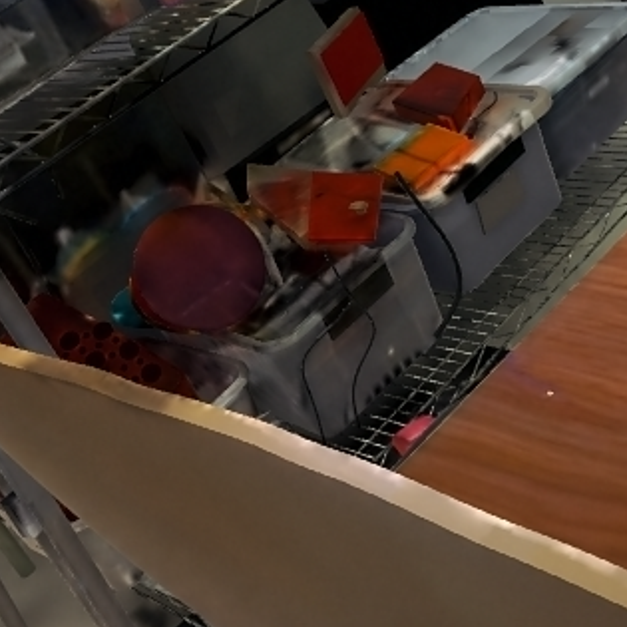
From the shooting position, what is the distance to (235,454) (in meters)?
0.195

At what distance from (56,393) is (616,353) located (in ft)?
0.813

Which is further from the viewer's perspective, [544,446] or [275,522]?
[544,446]

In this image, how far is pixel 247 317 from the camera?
163.5cm

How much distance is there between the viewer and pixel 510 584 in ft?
0.498

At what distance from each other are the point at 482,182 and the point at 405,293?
20.7 cm

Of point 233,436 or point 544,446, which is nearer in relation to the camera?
point 233,436

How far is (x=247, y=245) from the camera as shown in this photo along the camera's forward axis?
159.3cm

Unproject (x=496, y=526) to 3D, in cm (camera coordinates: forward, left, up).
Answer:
(14.8, -2.2, -2.6)

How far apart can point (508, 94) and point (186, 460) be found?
5.328ft

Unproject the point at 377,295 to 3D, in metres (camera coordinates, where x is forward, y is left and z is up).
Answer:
(1.551, -0.082, 0.023)

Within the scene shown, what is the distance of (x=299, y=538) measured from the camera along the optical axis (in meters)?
0.211

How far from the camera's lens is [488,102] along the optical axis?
1780mm

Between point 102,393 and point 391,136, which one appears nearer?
point 102,393

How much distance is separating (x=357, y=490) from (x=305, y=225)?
4.924 feet

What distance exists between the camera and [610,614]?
13.5 centimetres

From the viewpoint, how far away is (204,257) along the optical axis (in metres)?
1.586
